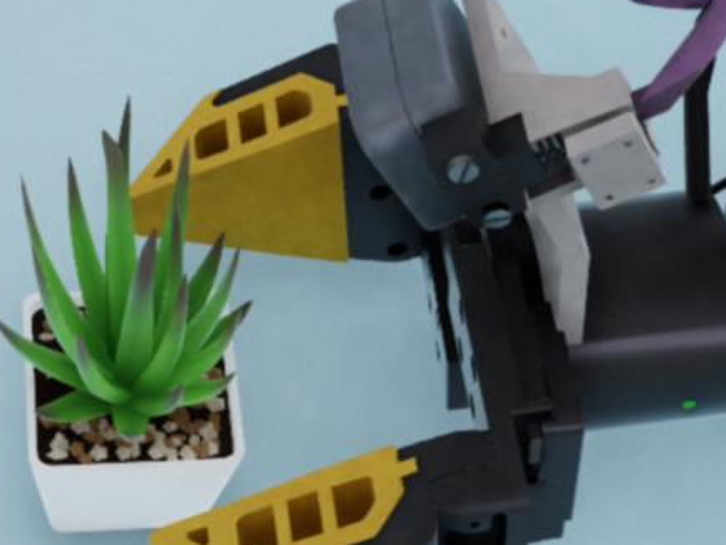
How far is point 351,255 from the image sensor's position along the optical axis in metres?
0.513

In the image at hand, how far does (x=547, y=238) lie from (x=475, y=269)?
0.020 m

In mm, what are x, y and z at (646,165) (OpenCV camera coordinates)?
(56, -21, 375)

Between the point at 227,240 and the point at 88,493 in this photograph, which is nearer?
the point at 88,493

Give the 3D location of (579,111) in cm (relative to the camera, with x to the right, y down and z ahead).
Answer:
(4.3, -3.2, 37.5)

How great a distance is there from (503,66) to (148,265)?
0.279ft

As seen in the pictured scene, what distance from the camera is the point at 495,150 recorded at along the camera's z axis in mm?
379

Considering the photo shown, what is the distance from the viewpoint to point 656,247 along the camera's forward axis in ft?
1.450

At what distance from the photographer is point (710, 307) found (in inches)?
17.25

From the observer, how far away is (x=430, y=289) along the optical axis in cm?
49.9

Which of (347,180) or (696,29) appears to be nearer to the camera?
(696,29)

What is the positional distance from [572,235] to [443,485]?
0.060 meters

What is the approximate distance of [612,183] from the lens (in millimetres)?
378

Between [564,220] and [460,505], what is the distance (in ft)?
0.210

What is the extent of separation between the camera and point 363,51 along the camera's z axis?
395 mm

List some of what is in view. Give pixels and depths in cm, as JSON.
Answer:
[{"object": "green aloe plant", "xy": [94, 436], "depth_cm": 45.0}]

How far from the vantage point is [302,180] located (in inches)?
19.03
